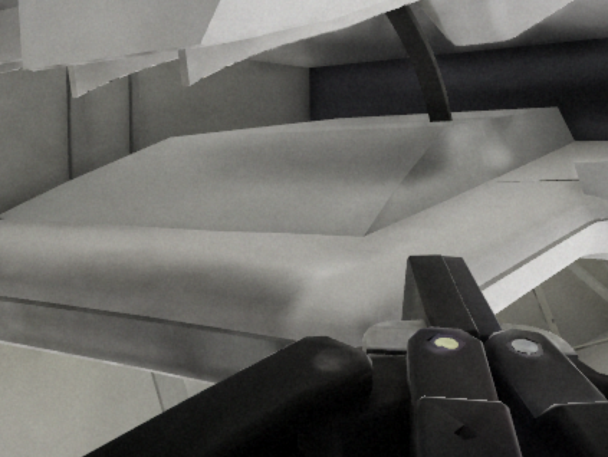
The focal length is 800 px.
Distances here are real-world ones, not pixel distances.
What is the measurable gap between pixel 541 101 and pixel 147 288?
1.033 ft

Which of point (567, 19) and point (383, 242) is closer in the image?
point (383, 242)

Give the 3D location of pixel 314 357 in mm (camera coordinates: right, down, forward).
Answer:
(1, 19, 120)

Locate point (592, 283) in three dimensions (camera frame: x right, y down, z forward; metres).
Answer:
(0.444, 0.085, 1.256)

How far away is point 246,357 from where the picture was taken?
0.185 meters

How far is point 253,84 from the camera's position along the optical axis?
0.502m

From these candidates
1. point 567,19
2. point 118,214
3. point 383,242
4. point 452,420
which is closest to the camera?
point 452,420

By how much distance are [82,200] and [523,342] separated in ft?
0.806

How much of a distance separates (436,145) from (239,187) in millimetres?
75

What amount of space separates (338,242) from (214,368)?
0.059 meters

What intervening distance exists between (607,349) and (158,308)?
1124mm

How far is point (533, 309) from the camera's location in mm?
1282

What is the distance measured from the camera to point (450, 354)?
12.2 cm

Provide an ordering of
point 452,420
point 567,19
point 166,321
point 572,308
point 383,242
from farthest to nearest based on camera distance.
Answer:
point 572,308 → point 567,19 → point 383,242 → point 166,321 → point 452,420

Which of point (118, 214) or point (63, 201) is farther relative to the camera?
point (63, 201)

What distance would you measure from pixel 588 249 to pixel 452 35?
90 mm

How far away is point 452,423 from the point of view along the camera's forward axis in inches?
3.85

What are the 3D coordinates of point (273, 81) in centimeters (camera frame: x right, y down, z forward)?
(-2.0, -9.6, 51.8)

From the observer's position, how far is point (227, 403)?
10.8 centimetres

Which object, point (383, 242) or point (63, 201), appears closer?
point (383, 242)

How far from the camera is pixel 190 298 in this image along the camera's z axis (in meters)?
0.201

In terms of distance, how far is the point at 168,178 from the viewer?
1.092ft

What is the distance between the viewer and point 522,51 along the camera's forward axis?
46.1cm
